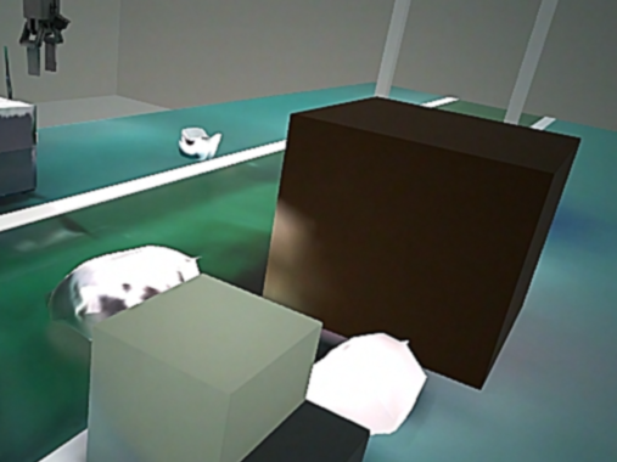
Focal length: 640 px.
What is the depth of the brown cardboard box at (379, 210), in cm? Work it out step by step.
Actual size ≈ 31.6 cm
Edges: (281, 176), (536, 266)
Size in the image = √((536 − 281)² + (266 − 176)²) = 270 px
Distance = focal length × actual size / size in the image = 640 × 31.6 / 270 = 74.9 cm
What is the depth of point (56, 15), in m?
1.296
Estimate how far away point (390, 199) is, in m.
0.727
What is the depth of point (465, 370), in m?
0.745
